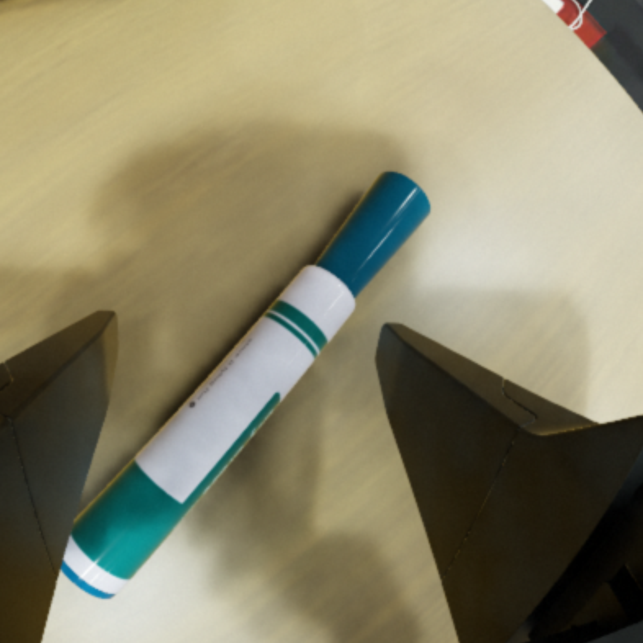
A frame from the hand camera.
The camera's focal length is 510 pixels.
### nearer the camera? point [431, 141] or the marker at [292, 326]
The marker at [292, 326] is closer.

### Depth of point [555, 0] from the viewer? (in centimeters) Roughly is fine.
About 119 cm from the camera.

### How far is point [555, 0] from the marker at [292, 326]? (in centimeters) Roughly is fine.
Estimated: 157 cm.

### Tell me: point [298, 123] or point [54, 193], which is nearer the camera?
Point [54, 193], it seems.

### Estimate how far from the lens point [472, 429] is. (in centimeters) Roughly is fine.
Looks like 8 cm.

